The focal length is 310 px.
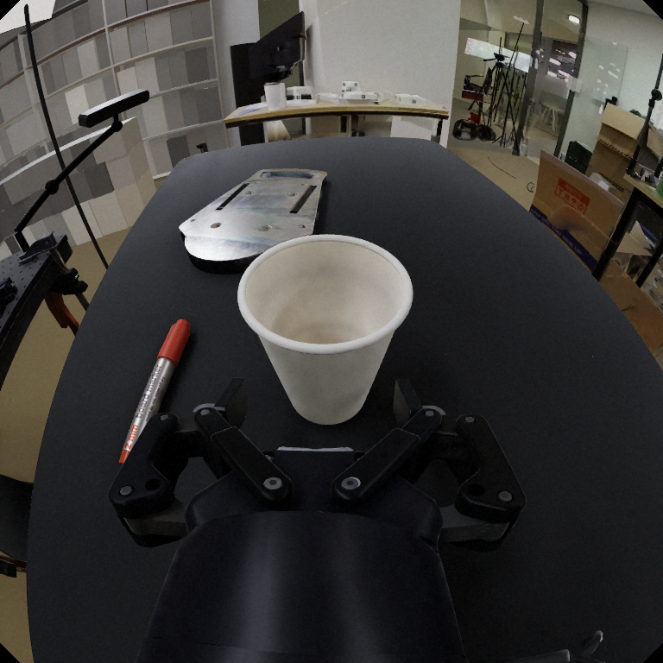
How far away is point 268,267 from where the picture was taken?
17.7 cm

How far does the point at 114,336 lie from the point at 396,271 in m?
0.287

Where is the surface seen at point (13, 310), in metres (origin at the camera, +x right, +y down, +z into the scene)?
(-0.480, -0.032, 0.297)

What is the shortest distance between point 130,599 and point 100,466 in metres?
0.107

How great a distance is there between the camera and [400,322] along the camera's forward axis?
0.452ft

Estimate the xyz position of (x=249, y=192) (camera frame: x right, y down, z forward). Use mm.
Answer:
(-126, -213, 440)

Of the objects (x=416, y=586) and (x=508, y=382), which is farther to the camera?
(x=508, y=382)

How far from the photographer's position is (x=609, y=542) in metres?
0.134

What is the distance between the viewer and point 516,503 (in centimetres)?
7.7

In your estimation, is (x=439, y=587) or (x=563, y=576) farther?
(x=563, y=576)

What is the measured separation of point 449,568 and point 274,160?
0.706 m

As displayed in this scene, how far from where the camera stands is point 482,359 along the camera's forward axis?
0.255 metres

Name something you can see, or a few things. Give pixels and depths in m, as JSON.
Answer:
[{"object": "white cup", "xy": [306, 325], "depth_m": 0.227}, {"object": "metal plate", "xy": [231, 220], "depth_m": 0.375}]

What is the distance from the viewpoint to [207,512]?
81 millimetres

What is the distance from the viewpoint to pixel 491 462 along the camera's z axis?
98 mm

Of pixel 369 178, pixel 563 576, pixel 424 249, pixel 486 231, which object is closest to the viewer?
pixel 563 576

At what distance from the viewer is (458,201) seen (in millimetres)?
462

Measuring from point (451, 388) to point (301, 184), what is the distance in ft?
1.220
